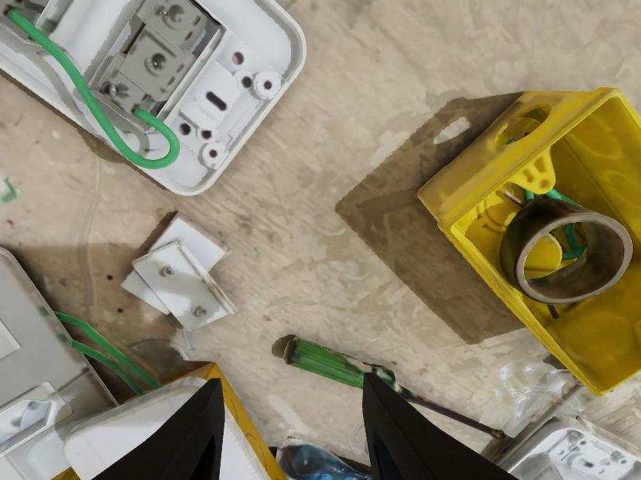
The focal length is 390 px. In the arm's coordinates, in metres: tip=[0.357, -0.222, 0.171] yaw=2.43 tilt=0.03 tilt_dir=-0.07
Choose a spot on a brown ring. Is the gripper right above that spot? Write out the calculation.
Brown ring: pixel (612, 264)
Going straight down, the gripper lands at: (293, 264)
Gap right in the image ≈ 0.131 m
Gap up in the image ≈ 0.009 m
Image right, in the arm's axes = (cos(yaw), sin(yaw)) = (cos(2.43), sin(2.43)) = (-0.757, 0.653)
Image up, in the arm's axes = (-sin(yaw), cos(yaw)) = (-0.653, -0.757)
Move = gap right * image right + gap up * image up = 0.131 * (-0.757, 0.653) + 0.009 * (-0.653, -0.757) = (-0.105, 0.079) m
Goal = tip + move = (0.357, -0.222) + (-0.105, 0.079) = (0.252, -0.143) m
Length of the move = sqrt((-0.105)^2 + 0.079^2) = 0.131 m
Lined up (within 0.02 m)? 0.131 >= 0.02, so no
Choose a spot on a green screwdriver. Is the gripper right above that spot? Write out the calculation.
Green screwdriver: pixel (318, 365)
Going straight down, the gripper lands at: (293, 264)
Gap right in the image ≈ 0.011 m
Gap up in the image ≈ -0.051 m
Image right, in the arm's axes = (cos(yaw), sin(yaw)) = (cos(2.43), sin(2.43)) = (-0.757, 0.653)
Image up, in the arm's axes = (-sin(yaw), cos(yaw)) = (-0.653, -0.757)
Move = gap right * image right + gap up * image up = 0.011 * (-0.757, 0.653) + (-0.051) * (-0.653, -0.757) = (0.025, 0.046) m
Goal = tip + move = (0.357, -0.222) + (0.025, 0.046) = (0.382, -0.176) m
Length of the move = sqrt(0.025^2 + 0.046^2) = 0.052 m
Lined up (within 0.02 m)? 0.052 >= 0.02, so no
